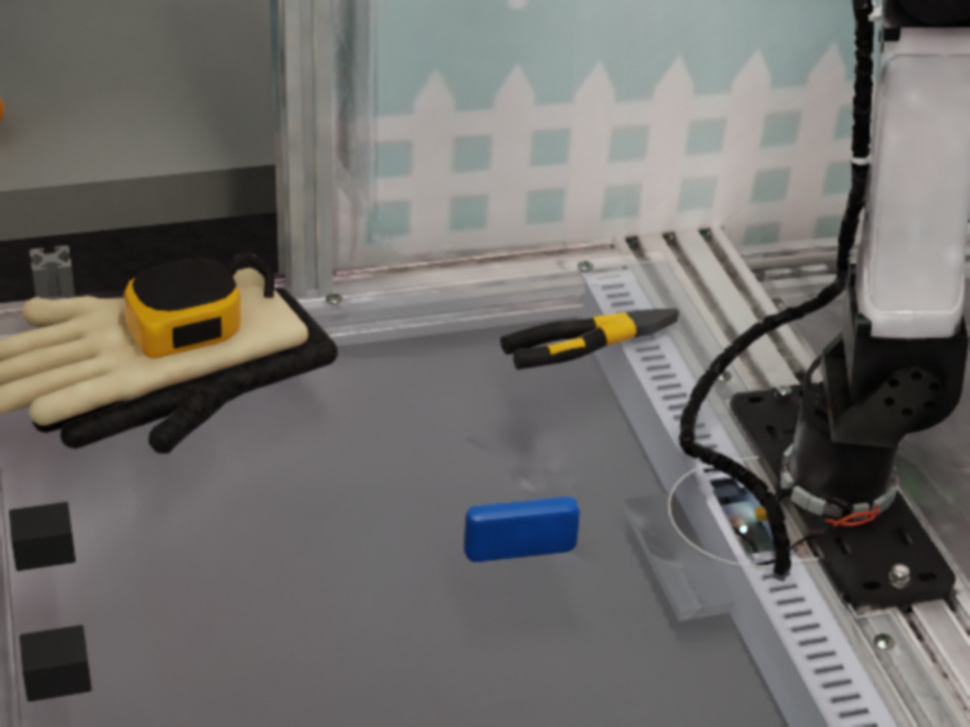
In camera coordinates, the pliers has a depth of 120.5 cm.
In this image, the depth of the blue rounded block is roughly 100.9 cm.
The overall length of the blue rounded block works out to 6.8 cm.
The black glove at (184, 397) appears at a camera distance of 111.5 cm.
